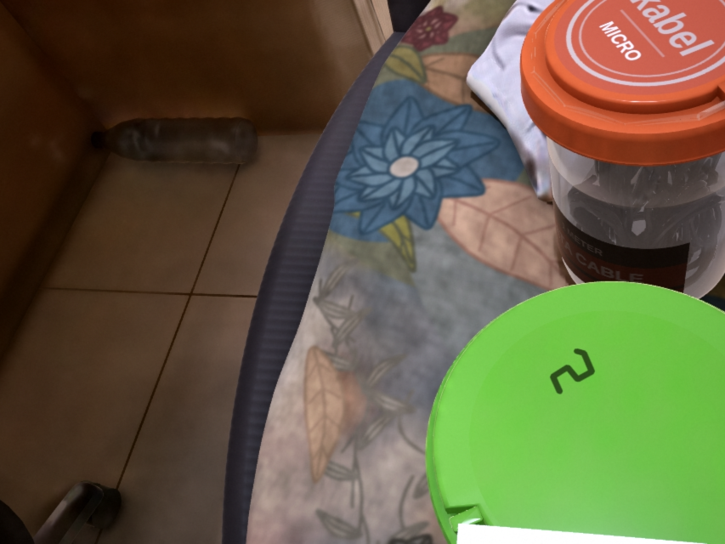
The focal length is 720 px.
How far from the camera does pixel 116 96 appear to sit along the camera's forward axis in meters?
1.287

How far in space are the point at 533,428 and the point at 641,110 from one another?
0.135 meters

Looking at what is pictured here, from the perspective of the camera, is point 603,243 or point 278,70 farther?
point 278,70

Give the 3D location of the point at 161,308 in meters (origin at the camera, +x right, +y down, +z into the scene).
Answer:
(-0.315, 0.058, 1.137)

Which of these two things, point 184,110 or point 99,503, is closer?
point 99,503

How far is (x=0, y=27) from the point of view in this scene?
1152 mm

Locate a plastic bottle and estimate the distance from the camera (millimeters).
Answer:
(142, 141), 1269 millimeters

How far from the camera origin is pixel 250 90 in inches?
46.86

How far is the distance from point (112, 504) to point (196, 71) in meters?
0.676

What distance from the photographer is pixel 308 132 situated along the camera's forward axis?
4.089 ft

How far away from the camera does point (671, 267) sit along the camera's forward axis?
13.58 inches

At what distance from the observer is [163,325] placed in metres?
1.118

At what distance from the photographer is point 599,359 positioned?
218 mm

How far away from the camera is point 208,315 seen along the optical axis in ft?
3.613

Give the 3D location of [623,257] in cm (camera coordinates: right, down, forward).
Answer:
(12.6, -0.7, 34.6)

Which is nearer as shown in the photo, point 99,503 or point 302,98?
point 99,503

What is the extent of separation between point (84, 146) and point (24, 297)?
300 millimetres

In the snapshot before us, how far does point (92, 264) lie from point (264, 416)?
0.913 m
